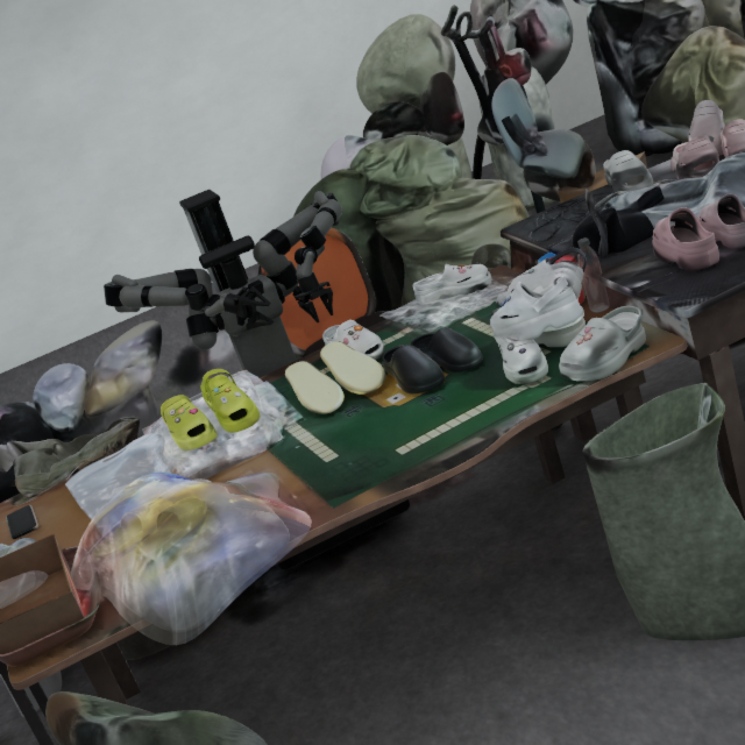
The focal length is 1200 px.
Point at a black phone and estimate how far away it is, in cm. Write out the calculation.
Pixel: (16, 524)
Edges: (8, 528), (34, 516)
Apparent span = √((34 - 8)² + (528 - 516)²) = 29 px
True span ≈ 7.8 cm
Depth = focal length · true span / apparent span = 1200 · 7.8 / 29 = 322.8 cm
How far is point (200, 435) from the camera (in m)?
3.294
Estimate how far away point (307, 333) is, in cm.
464.3
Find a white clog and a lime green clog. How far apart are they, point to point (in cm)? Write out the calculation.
White clog: pixel (438, 283), depth ≈ 385.4 cm
Lime green clog: pixel (178, 421), depth ≈ 332.3 cm
Gap in the image plane ≈ 85.9 cm
Depth gap = 385.4 - 332.3 = 53.1 cm
Total distance = √(gap in the image plane² + depth gap²) = √(85.9² + 53.1²) = 101.0 cm
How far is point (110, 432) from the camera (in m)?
3.673
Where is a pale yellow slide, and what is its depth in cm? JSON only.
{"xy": [309, 389], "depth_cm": 343.6}
